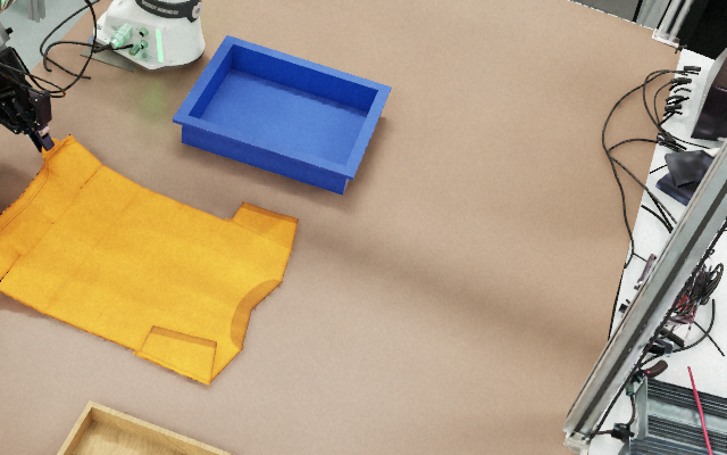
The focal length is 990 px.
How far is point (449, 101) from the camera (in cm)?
208.9
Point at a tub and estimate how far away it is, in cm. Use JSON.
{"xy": [259, 116], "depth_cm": 195.5}
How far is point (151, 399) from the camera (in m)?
1.51
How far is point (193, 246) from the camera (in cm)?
171.0
